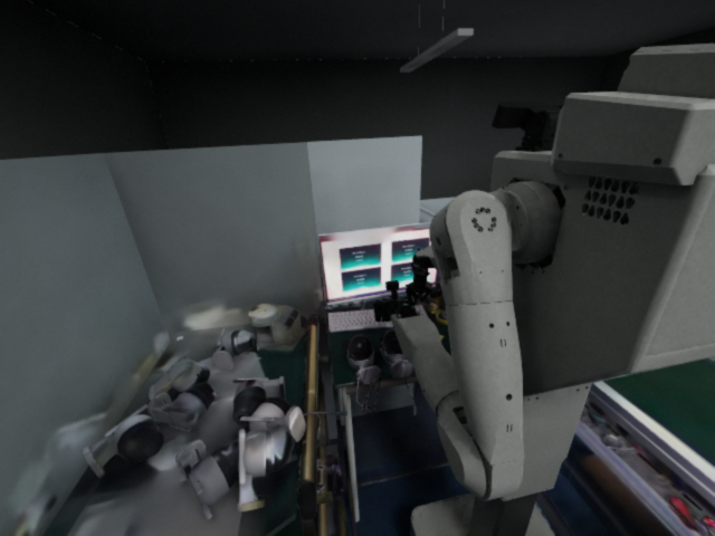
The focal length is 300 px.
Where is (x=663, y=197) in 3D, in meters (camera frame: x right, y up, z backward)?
(0.363, 0.084, -0.360)

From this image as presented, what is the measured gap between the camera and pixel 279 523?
0.65m

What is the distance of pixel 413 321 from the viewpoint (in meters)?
0.85

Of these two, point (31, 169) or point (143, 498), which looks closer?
point (143, 498)

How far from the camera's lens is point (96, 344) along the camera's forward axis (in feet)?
3.02

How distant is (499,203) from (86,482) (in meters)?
1.13

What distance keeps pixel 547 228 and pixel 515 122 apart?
280 mm

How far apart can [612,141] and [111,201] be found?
53.85 inches

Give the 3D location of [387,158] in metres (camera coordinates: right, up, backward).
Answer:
(0.131, 0.487, -1.340)

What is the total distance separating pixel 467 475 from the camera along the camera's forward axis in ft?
1.69

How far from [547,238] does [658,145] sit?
20.7 cm

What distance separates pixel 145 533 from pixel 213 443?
8.21 inches

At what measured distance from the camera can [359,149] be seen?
1.30 meters

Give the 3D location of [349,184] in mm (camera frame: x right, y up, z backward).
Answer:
(-37, 372, -1354)

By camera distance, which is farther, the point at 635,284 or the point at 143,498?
the point at 143,498

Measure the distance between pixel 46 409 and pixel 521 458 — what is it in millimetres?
1051

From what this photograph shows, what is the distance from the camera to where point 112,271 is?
3.370ft

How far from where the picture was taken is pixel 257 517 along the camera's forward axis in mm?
657

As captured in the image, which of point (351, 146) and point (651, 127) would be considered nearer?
point (651, 127)

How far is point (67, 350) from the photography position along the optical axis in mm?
814

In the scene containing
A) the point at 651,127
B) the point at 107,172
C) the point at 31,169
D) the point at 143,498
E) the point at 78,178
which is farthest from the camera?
the point at 107,172

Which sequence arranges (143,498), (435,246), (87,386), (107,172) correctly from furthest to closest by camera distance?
(107,172) → (87,386) → (143,498) → (435,246)

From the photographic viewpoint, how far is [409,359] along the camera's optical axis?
0.81 m
